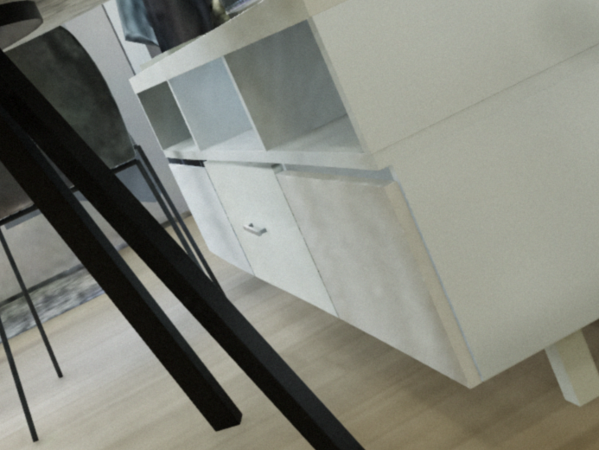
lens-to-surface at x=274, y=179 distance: 1.7 m
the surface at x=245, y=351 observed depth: 1.2 m
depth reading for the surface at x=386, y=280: 1.4 m
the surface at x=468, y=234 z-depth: 1.2 m
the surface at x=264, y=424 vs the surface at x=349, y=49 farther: the surface at x=264, y=424
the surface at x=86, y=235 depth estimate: 1.6 m
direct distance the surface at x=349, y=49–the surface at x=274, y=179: 0.6 m
